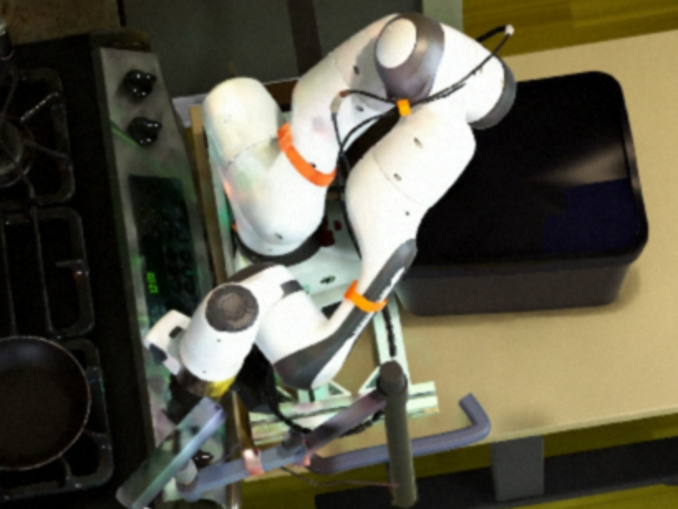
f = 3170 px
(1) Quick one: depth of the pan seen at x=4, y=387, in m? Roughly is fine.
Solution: The distance from the camera to the pan seen at x=4, y=387 comes out to 4.5 m.
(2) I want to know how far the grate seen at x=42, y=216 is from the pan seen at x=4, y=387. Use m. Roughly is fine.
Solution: Measured point to point, the grate seen at x=42, y=216 and the pan seen at x=4, y=387 are 0.3 m apart.
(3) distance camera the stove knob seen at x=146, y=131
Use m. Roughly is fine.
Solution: The camera sees the stove knob seen at x=146, y=131 at a depth of 4.7 m.
